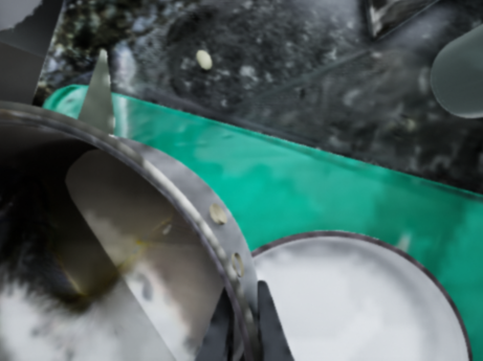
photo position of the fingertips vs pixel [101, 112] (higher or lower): Lower
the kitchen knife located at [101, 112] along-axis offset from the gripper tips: 0.128 meters
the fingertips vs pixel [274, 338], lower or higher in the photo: Higher
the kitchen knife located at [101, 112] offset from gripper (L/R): Left: 0.108 meters
